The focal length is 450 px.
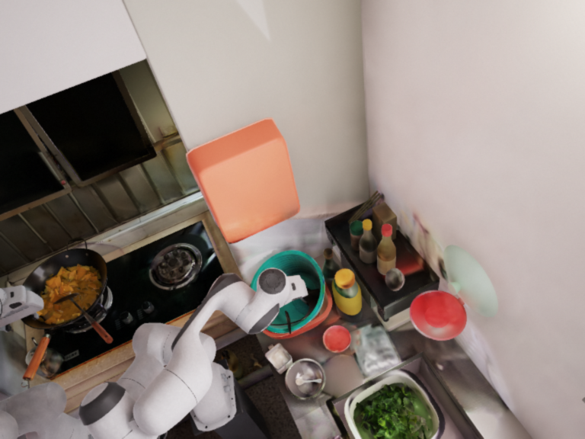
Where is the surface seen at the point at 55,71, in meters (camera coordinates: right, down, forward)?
(-0.480, -0.301, 0.909)

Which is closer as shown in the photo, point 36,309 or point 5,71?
point 5,71

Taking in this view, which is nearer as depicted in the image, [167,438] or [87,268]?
[87,268]

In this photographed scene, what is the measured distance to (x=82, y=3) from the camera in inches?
33.39

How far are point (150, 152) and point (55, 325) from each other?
2.442 ft

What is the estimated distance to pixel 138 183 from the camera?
6.287 ft

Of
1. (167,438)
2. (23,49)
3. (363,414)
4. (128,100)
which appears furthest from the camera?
(167,438)

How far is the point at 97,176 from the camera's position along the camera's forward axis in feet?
5.686

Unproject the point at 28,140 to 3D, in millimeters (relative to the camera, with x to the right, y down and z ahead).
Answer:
(-917, -274, 1555)

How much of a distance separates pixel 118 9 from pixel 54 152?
908 millimetres

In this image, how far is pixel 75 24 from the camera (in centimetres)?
86.7

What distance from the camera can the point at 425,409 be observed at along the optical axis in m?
1.427

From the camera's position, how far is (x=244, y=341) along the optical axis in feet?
7.646

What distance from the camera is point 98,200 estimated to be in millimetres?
1890

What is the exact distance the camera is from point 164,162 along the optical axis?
190.4cm

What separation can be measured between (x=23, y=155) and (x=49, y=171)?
99mm

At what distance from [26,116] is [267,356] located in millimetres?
1141
